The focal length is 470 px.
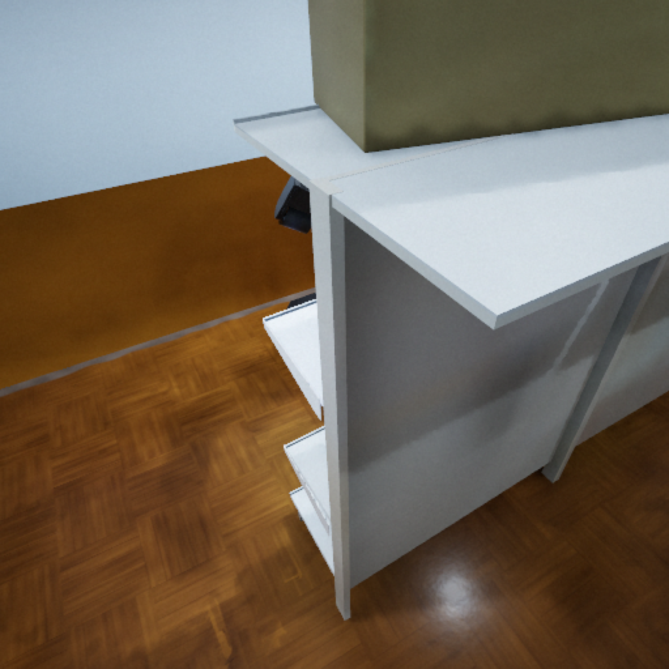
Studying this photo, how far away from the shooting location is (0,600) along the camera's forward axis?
145.4 centimetres

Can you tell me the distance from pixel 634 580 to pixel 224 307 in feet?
6.812

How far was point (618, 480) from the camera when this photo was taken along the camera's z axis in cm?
171.5

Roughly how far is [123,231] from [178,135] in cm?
48.1

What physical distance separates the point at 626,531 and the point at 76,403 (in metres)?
2.230

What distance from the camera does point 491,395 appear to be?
44.80 inches

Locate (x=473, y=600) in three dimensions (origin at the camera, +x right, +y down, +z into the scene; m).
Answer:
(0.423, 0.808, 1.416)

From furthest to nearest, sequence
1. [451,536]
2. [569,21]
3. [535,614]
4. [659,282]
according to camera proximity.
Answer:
[451,536], [535,614], [659,282], [569,21]

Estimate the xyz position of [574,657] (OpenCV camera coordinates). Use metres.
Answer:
(0.667, 0.900, 1.296)

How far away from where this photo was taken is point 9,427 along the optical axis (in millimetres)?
1988

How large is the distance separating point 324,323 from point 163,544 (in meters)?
1.275

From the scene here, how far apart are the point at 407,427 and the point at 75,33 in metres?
1.722

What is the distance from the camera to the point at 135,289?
2.216 meters

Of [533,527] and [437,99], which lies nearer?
[437,99]

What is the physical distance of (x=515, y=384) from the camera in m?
1.174

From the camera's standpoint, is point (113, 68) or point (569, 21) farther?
point (113, 68)

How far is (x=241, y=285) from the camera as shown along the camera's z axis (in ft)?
8.174

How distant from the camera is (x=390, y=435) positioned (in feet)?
3.262

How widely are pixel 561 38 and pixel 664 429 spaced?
181.0cm

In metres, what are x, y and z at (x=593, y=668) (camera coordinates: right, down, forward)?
(0.710, 0.914, 1.276)

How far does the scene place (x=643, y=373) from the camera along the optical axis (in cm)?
164.1

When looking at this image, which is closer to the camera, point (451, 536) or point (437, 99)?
point (437, 99)

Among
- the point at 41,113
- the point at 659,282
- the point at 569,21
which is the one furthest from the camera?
the point at 41,113
